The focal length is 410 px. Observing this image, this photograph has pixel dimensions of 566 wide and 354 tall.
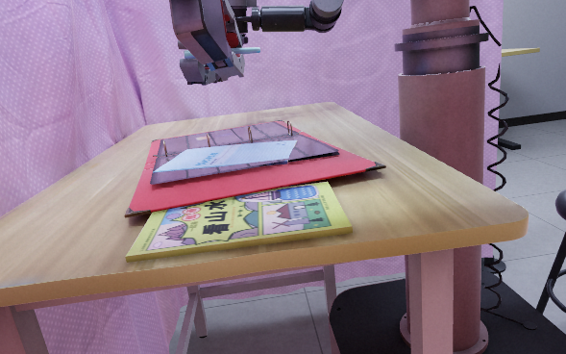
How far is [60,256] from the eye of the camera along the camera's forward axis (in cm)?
40.5

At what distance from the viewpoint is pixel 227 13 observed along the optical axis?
68.2cm

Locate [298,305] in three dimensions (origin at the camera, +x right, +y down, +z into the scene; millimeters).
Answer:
(58, 480, 1539)

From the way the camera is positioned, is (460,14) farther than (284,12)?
No

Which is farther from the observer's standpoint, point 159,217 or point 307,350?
point 307,350

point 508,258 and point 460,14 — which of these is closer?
point 460,14

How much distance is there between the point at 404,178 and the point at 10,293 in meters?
0.43

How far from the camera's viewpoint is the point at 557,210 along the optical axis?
3.499ft

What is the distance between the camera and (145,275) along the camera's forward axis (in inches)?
14.10

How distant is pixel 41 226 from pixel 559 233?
2035 millimetres

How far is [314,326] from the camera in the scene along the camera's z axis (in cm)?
141.1

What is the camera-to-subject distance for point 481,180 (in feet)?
2.62

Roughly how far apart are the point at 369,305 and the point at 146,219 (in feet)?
2.57

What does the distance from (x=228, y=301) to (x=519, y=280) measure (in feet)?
3.62

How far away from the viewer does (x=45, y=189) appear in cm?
66.6

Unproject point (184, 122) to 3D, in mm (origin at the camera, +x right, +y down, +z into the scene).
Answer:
(-294, -163, 1234)

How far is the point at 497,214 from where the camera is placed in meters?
0.38
